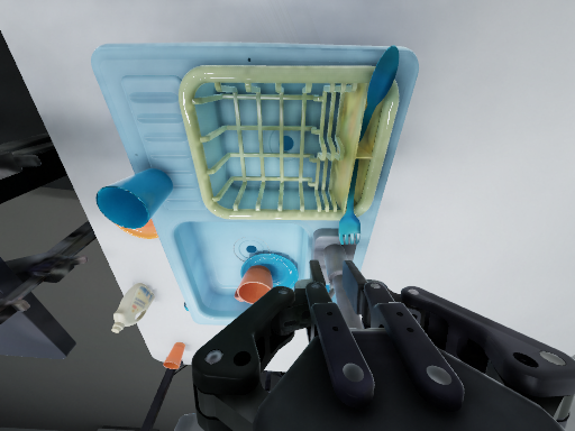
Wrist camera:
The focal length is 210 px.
From where this photo was taken, how far away is the cream toy located at (130, 301)?
[A] 24 inches [B] 34 inches [C] 17 inches
=> [C] 17 inches
Can you estimate how far the point at (511, 305) is from the blue cup located at (131, 202)?
[A] 47 inches [B] 30 inches
=> [B] 30 inches
Estimate depth: the point at (18, 190).
[A] 16 inches [B] 9 inches
=> [A] 16 inches
How far off is the blue toy fork located at (353, 222) from the yellow-green drying rack located at (356, 78)?
[A] 2 inches [B] 3 inches [C] 5 inches
=> [C] 5 inches
Distance from the cream toy located at (130, 301) to the orange cup located at (175, 357)?
[A] 5 inches [B] 10 inches
=> [B] 10 inches
